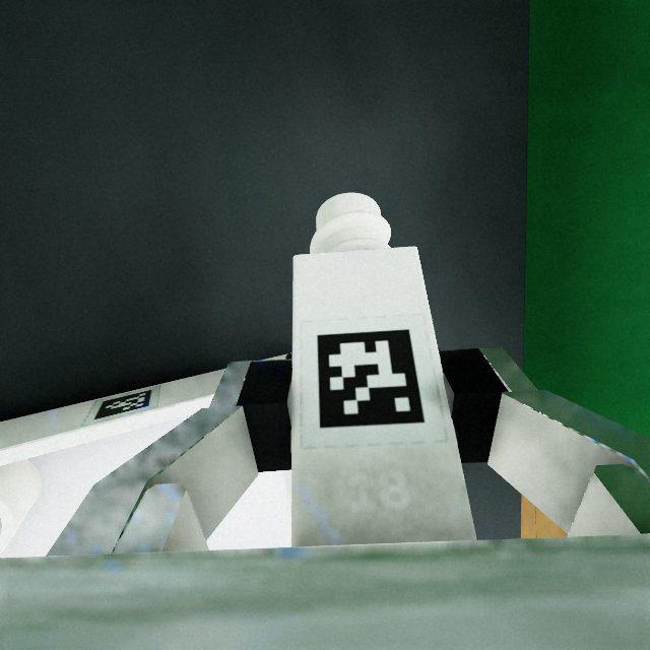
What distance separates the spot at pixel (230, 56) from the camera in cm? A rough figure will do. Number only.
16
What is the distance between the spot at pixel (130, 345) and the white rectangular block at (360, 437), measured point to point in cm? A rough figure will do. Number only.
14
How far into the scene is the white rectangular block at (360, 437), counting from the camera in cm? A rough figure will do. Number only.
6
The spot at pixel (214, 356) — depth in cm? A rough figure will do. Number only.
18
